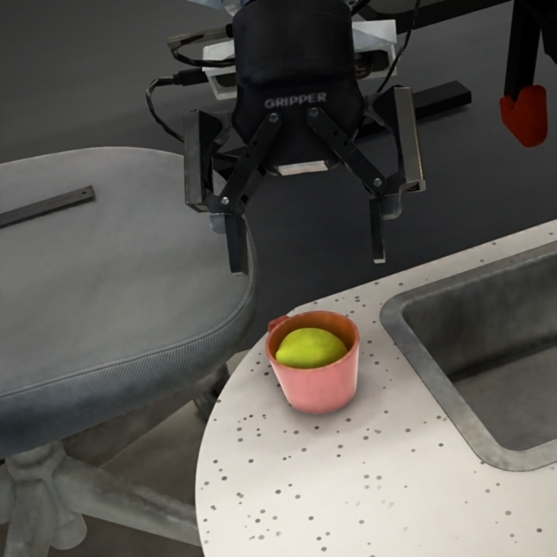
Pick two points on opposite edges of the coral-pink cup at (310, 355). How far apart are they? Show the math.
Real size ≈ 6.5 cm
Edge pixels: (307, 412), (314, 311)
Size in pixels = √((314 − 307)² + (412 − 311)²) = 101 px
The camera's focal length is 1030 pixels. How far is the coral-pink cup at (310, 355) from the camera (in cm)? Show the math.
Distance = focal length × real size ÷ size in pixels = 1030 × 6.5 ÷ 101 = 66.3 cm
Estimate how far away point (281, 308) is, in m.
1.67
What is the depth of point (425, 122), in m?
2.10
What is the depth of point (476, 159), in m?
1.95
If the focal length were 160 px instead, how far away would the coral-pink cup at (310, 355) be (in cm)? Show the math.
Distance = focal length × real size ÷ size in pixels = 160 × 6.5 ÷ 101 = 10.3 cm
